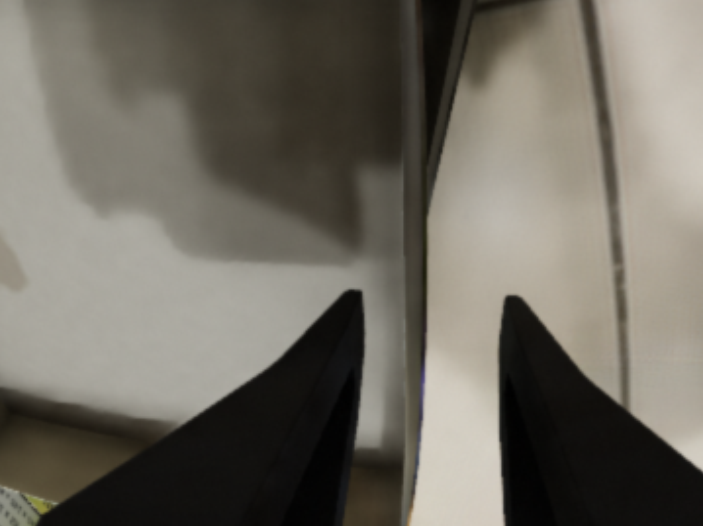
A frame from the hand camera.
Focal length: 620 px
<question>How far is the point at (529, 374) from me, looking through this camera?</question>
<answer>8.2 cm.</answer>
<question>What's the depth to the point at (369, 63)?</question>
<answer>The point at (369, 63) sits about 10.4 cm away.</answer>
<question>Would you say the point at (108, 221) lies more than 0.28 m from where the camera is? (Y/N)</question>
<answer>N</answer>
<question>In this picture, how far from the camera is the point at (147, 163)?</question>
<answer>Approximately 12.3 cm.</answer>
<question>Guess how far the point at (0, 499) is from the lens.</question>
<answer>23.6 cm from the camera.</answer>
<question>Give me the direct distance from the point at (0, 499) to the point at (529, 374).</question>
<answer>~25.7 cm</answer>
